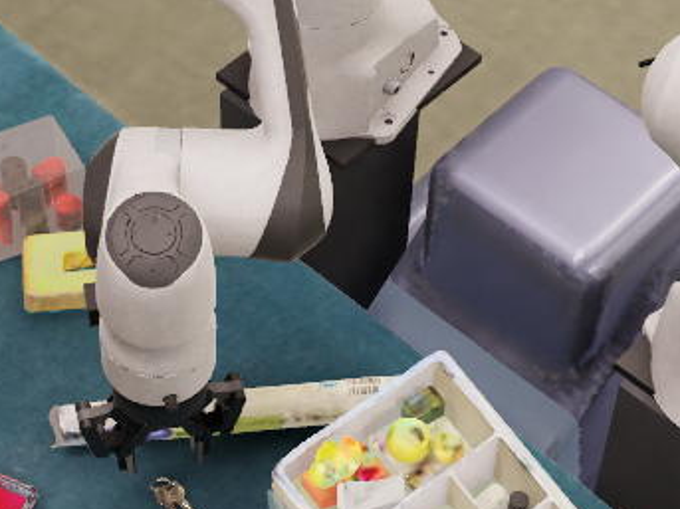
The distance between the lens and the translucent box at column 24, row 171 is 6.5 feet.
The camera's distance to the round yellow toy at column 403, row 442 comes out to 5.3 feet.
Along the camera's viewing axis, the silver keys at column 179, row 492 are 6.1 feet out.
distance from the silver keys at column 179, row 492 to the round yellow toy at column 403, row 442 is roughly 1.0 feet
